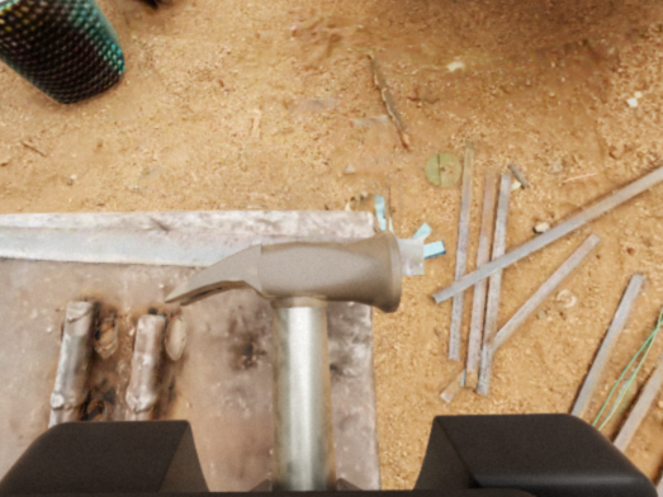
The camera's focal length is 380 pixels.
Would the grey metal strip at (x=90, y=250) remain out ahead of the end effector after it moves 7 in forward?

no

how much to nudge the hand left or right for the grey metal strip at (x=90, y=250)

To line the gripper up with the grey metal strip at (x=90, y=250), it needs to move 4.5 in left.

